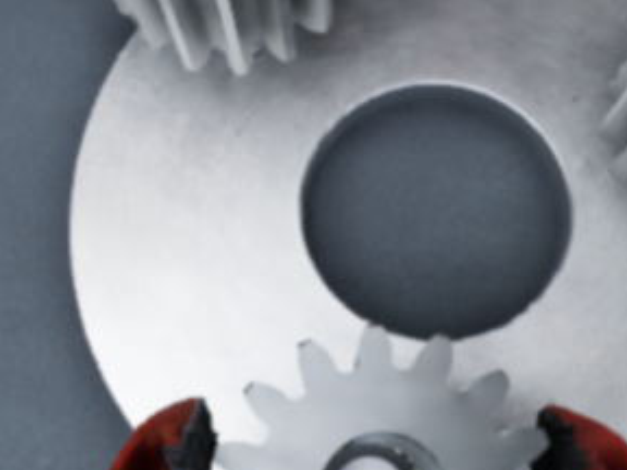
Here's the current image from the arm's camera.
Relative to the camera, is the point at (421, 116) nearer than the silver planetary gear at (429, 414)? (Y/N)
N
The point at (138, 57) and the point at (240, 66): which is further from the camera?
point at (138, 57)
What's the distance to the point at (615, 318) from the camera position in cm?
13.5
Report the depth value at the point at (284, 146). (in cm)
14.7
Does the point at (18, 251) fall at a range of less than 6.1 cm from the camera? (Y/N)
N
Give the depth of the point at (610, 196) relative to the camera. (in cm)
14.2
